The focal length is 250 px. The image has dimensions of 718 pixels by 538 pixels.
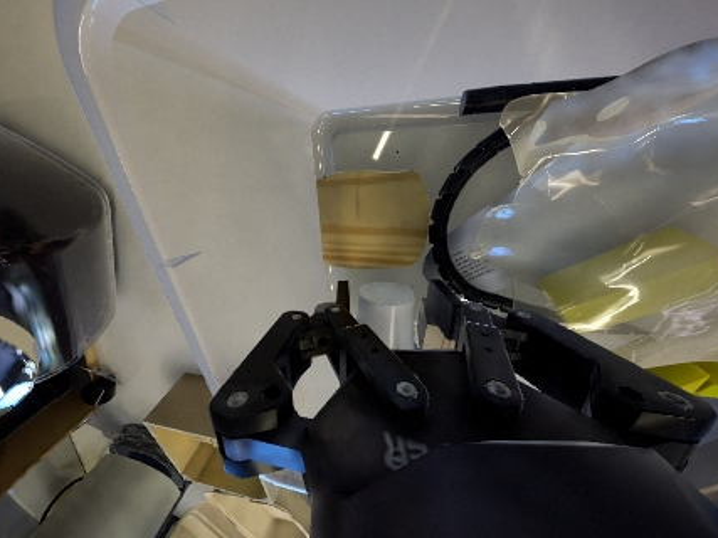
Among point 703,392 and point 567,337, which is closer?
point 567,337

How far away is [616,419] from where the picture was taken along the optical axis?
0.08m

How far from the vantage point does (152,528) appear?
340 mm

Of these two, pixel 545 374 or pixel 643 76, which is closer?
pixel 643 76

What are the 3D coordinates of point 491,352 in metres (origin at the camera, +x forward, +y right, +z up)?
(0.090, 0.043, -0.027)

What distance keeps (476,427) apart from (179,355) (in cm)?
33.7

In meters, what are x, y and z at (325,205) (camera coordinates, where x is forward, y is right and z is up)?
(0.157, -0.024, 0.041)

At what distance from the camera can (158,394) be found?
336 millimetres

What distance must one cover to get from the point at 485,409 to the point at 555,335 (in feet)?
0.19

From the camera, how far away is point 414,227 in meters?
0.16

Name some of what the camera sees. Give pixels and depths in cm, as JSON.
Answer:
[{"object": "wooden block", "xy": [372, 216], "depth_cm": 15.7}]

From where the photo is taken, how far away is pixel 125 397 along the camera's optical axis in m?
0.36

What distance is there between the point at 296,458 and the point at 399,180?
0.14 meters

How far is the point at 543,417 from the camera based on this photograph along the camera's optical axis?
0.246 feet

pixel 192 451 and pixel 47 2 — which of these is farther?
pixel 192 451

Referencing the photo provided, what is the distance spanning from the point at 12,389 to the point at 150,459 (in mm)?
393

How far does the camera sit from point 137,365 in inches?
12.13

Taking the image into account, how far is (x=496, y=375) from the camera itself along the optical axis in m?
0.08
